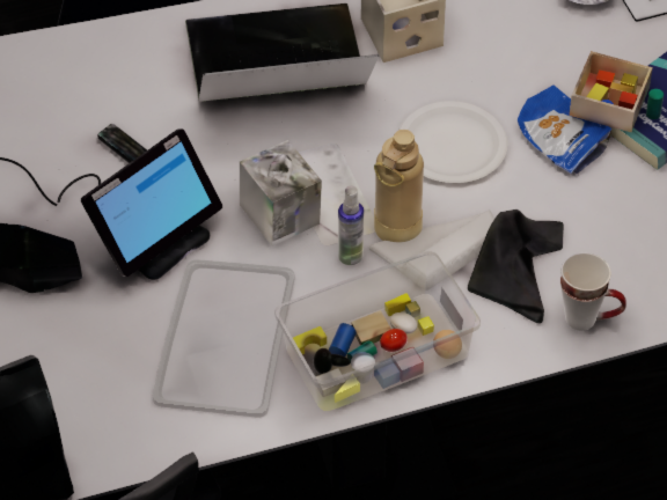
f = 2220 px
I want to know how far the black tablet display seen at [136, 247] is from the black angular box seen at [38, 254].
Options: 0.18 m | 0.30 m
0.18 m
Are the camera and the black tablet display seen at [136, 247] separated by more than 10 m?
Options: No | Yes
No
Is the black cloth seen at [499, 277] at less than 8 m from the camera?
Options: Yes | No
Yes
